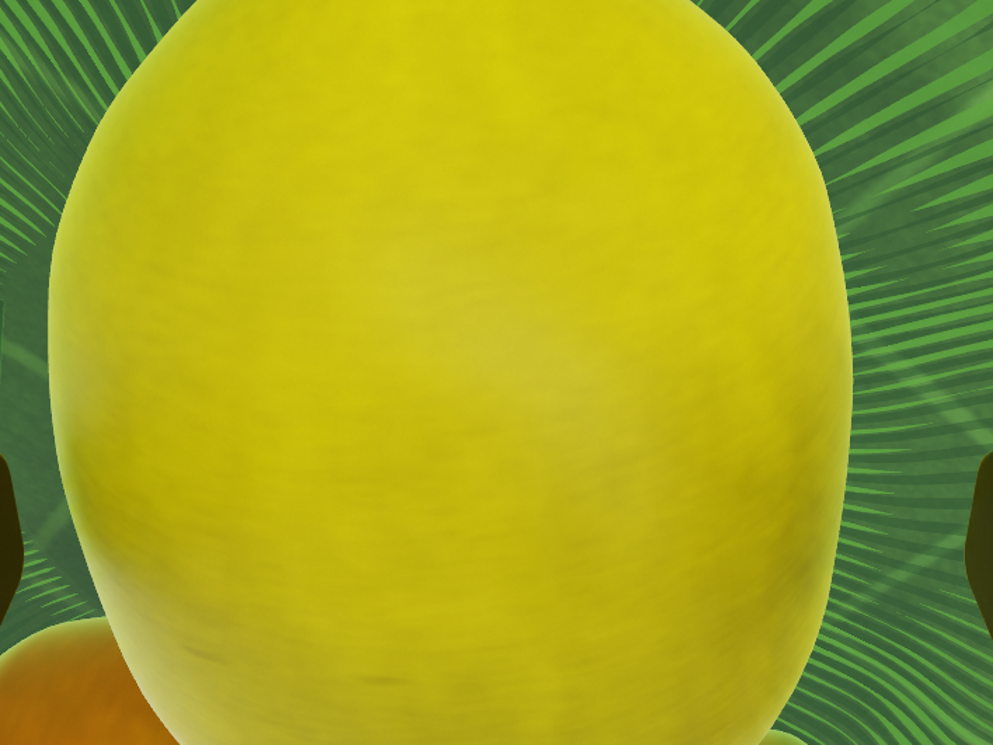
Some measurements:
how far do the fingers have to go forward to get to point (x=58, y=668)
43 mm.
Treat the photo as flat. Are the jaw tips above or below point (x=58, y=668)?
Above.
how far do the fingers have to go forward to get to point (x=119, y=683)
40 mm.
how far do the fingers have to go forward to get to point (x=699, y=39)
7 mm.
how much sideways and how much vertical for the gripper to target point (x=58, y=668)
Left 54 mm; down 51 mm.
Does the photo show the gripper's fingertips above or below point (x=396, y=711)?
Above.
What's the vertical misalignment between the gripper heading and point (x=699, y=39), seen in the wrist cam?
Up 32 mm.
